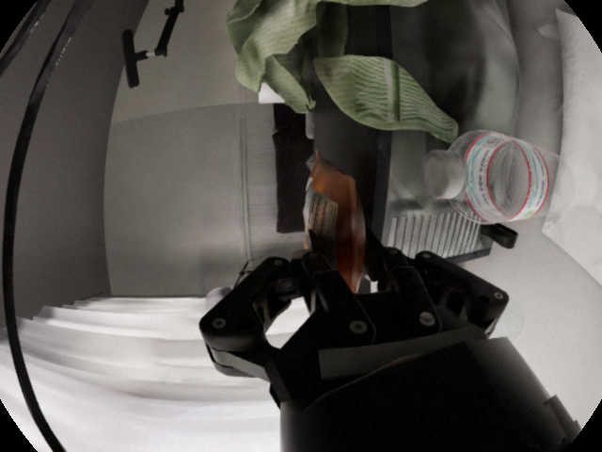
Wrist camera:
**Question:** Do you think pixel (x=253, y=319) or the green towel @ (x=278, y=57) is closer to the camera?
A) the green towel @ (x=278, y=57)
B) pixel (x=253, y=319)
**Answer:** B)

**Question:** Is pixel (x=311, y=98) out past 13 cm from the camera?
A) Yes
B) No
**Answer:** A)

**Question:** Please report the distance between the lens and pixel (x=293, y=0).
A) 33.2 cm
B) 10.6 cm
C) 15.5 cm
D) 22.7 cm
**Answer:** B)

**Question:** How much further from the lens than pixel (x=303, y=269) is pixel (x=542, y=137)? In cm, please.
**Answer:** 3.0 cm

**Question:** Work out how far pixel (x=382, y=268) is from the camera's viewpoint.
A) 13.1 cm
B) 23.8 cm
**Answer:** A)

